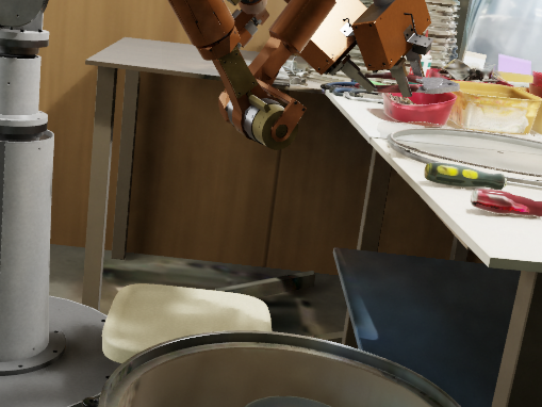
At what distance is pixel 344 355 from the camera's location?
1.030 meters

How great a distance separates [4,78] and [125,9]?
1.628 m

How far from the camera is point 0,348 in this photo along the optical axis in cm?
147.6

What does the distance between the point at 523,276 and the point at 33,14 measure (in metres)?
0.860

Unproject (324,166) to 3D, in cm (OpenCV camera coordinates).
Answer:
(19.9, -13.8, 312.0)

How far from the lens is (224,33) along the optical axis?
43.17 inches

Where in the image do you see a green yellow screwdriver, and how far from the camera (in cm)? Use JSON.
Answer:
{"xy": [472, 180], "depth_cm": 122.3}

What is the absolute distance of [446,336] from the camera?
1641 mm

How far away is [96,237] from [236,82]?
135.5 centimetres

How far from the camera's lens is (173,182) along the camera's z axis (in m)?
3.114

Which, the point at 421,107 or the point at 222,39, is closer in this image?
the point at 222,39

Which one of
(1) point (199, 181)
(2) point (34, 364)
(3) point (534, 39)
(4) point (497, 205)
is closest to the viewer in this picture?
(4) point (497, 205)

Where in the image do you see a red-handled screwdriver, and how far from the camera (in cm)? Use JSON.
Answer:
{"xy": [502, 200], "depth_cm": 109.4}

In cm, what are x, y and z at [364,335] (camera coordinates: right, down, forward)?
(17.9, 25.1, 159.3)

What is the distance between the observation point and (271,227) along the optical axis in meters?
3.177

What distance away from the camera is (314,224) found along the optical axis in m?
3.180

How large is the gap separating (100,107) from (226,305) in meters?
0.925

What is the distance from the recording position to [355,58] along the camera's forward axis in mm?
2230

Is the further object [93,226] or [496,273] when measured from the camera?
[93,226]
